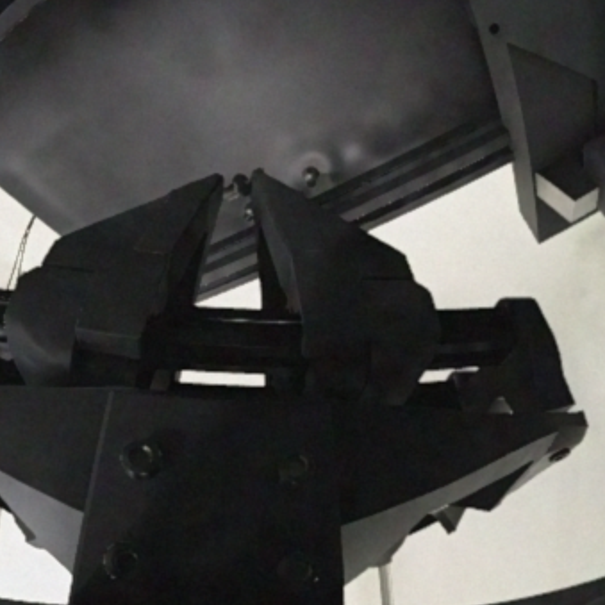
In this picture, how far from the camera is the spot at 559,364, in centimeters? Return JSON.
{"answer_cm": 9.2}
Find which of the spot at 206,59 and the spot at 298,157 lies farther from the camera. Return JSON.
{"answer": "spot at 298,157"}
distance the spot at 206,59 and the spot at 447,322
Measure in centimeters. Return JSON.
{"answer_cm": 13.2}
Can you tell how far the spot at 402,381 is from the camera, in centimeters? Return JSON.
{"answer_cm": 8.5}
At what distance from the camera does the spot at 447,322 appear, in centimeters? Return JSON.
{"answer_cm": 9.8}
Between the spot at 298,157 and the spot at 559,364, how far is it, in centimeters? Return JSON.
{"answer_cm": 15.2}
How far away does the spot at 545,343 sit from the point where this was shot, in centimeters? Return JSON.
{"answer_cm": 9.3}
